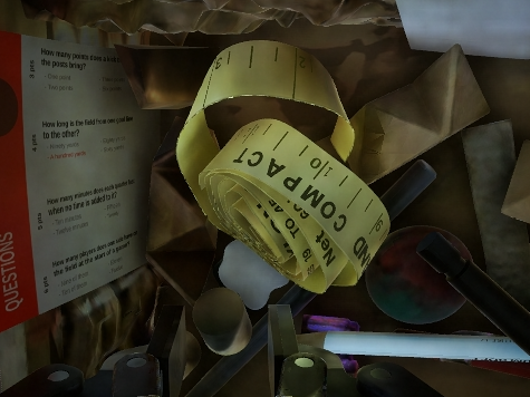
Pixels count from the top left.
**Align with the point at [127, 308]: left or right?
1) right
2) left**
2

**Determine whether the gripper is lined up with the point at [169, 284] to a tolerance of 1 cm.
1) Yes
2) No**
2

**What's the along-axis gap between the gripper tips and the point at [169, 284]?
1) 7.2 cm
2) 3.3 cm
3) 1.6 cm**
2

**how far to the point at [260, 35] from gripper tips in each direction
1) right by 1.2 cm; down by 9.9 cm; forward by 2.8 cm
2) right by 1.2 cm; up by 9.9 cm; forward by 2.8 cm**
2

**tcp to the point at [127, 308] along the approach axis, how far**
0.9 cm

